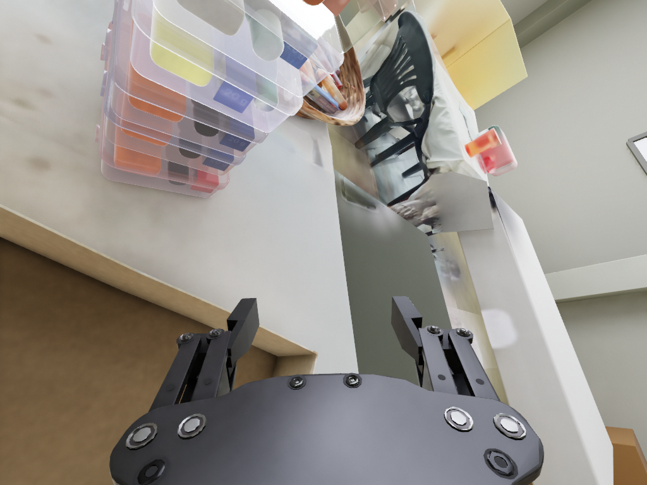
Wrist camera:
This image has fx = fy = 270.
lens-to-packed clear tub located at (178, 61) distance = 153 millimeters
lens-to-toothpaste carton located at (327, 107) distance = 502 millimeters
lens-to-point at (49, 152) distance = 218 millimeters
